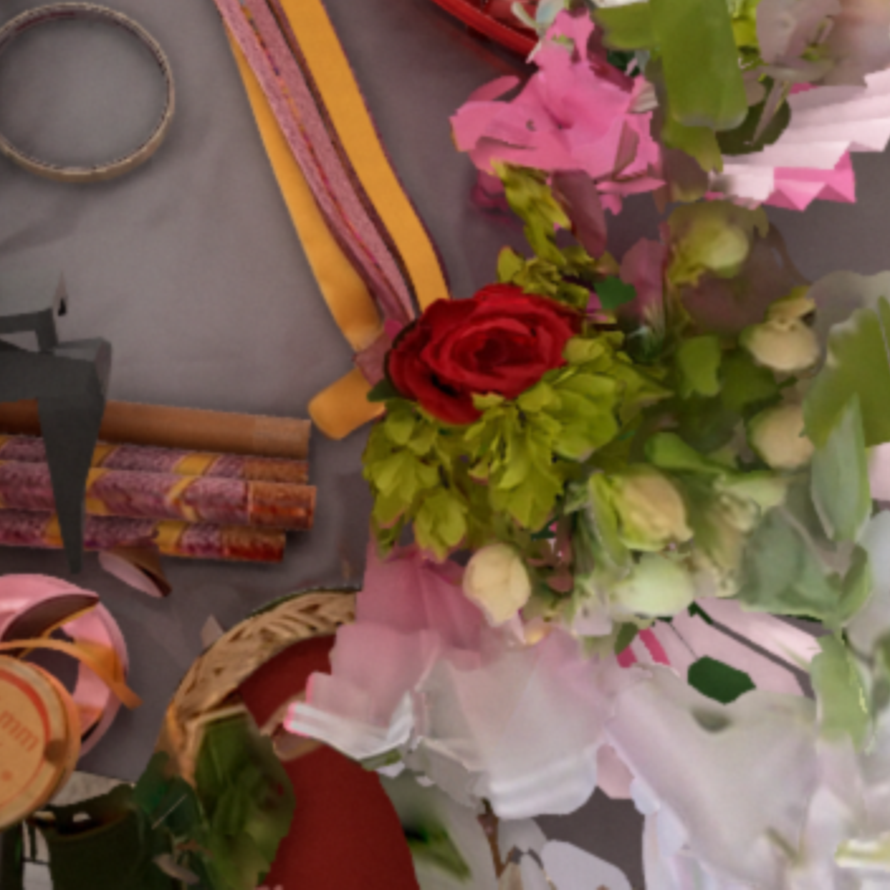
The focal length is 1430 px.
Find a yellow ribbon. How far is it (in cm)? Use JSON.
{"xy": [340, 292], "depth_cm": 63.7}
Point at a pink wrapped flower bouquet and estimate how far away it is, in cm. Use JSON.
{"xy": [623, 476], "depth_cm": 43.5}
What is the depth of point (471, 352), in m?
0.500
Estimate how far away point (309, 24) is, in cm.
66.0
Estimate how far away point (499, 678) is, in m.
0.450
